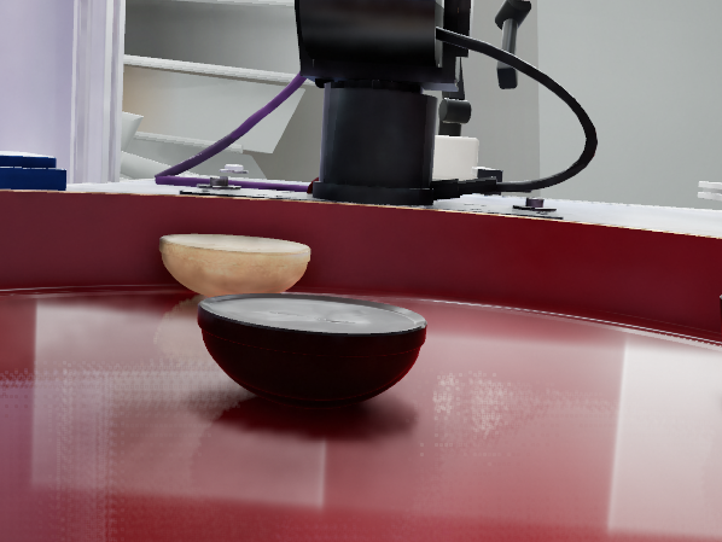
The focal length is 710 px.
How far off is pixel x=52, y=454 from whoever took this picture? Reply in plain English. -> Looking through the camera, pixel x=52, y=454 is about 9.5 centimetres away.
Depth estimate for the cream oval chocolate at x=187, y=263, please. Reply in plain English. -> Relative to the camera, the cream oval chocolate at x=187, y=263 sits at a depth of 18.3 centimetres.
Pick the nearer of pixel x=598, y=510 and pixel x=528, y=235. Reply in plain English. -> Of pixel x=528, y=235 and pixel x=598, y=510, the one nearer the lens is pixel x=598, y=510.
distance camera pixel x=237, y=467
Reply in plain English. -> From the viewpoint of this photo, pixel x=237, y=467 is 9.3 centimetres away.
